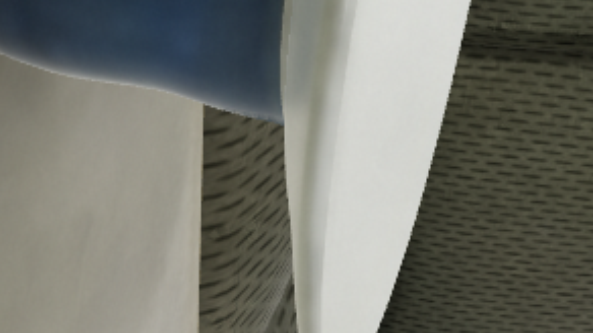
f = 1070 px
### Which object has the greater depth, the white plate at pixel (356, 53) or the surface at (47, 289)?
the surface at (47, 289)

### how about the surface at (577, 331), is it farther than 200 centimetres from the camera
no

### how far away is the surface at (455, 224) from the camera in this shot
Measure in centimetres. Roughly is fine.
106 centimetres

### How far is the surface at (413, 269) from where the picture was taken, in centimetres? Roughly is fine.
110 centimetres

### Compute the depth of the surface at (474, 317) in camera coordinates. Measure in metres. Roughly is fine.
1.12 metres

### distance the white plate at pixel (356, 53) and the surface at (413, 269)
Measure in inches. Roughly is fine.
37 inches

